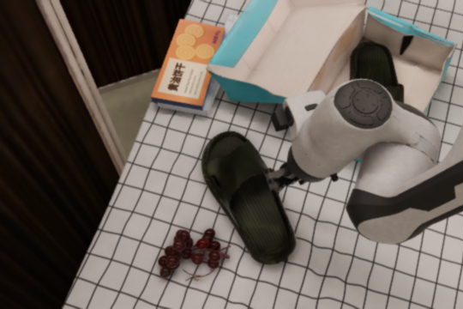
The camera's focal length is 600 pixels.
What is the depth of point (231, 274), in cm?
105.8
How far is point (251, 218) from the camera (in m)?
1.09
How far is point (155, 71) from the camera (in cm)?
202.0
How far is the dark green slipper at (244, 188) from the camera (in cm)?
117.9
